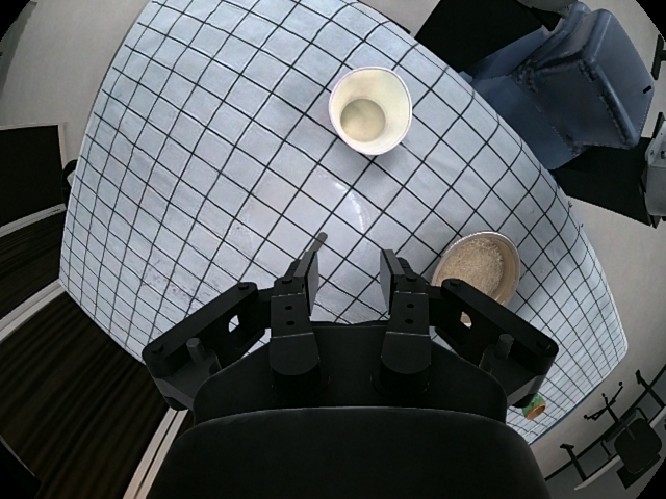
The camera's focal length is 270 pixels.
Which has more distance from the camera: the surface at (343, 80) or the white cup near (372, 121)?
the white cup near (372, 121)
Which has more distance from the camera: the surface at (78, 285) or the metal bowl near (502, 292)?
the surface at (78, 285)
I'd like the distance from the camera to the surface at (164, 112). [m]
around 0.278 metres
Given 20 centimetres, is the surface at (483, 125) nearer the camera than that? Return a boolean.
false
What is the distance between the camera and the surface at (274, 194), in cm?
around 31.5 centimetres
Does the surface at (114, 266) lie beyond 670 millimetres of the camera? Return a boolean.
false
